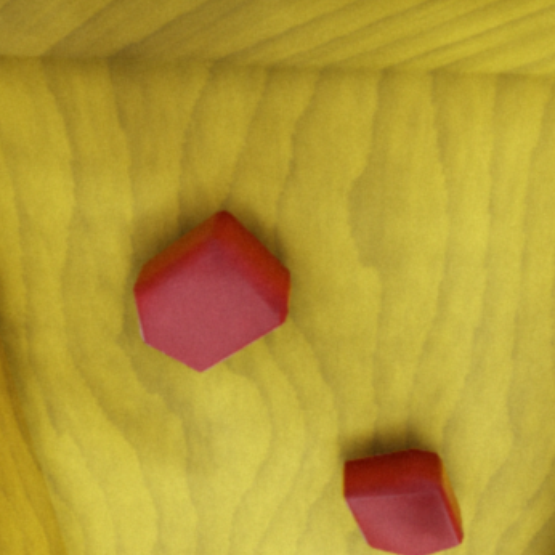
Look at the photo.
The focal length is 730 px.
What's the distance from my viewpoint to the small red block near (403,507)?
10.0 centimeters.
What's the distance from my viewpoint to the point at (72,145)?
7.9 centimeters.
What's the distance from my viewpoint to the point at (175,196)?
8.2 centimeters.
